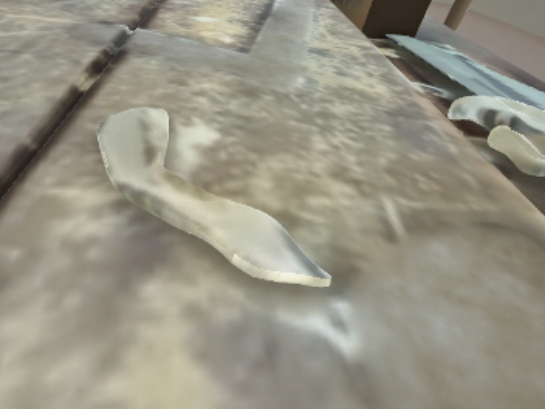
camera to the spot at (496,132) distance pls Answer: around 14.7 cm
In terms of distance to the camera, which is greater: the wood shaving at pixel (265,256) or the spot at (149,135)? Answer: the spot at (149,135)
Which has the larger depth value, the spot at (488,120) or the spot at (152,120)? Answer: the spot at (488,120)
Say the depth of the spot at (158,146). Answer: around 7.6 cm
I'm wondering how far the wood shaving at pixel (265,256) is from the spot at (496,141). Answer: around 13.3 cm
